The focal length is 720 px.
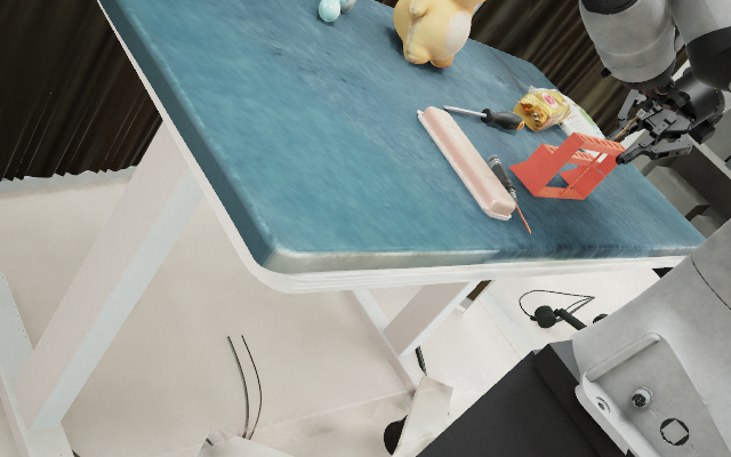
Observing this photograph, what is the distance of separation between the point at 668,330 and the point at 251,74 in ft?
1.570

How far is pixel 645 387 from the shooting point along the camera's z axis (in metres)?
0.623

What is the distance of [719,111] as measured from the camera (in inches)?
43.52

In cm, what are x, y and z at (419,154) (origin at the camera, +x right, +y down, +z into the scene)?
(6.6, -9.0, 88.2)

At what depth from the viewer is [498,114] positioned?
1142mm

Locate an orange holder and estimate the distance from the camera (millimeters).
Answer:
(528,173), 1029 millimeters

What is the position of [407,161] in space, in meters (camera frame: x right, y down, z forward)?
(0.049, -0.078, 0.843)

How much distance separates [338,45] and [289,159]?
0.372 metres

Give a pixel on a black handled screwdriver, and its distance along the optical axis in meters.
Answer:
(487, 115), 1.129 meters

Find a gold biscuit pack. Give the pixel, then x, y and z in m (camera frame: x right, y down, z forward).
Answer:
(532, 106), at (0.288, -0.209, 1.242)

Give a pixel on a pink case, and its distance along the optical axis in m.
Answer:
(492, 193), 0.867 m

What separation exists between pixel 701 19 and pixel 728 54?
0.153ft

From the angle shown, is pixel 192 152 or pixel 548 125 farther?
pixel 548 125

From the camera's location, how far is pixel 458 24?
43.52 inches

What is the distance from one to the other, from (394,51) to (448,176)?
0.330 metres

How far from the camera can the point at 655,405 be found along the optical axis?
619 millimetres

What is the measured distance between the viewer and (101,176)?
1.603 m

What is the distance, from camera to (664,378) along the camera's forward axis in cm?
61.3

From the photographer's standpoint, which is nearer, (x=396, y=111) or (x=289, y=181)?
(x=289, y=181)

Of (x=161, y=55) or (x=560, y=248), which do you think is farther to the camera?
(x=560, y=248)

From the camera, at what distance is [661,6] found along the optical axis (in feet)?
2.415
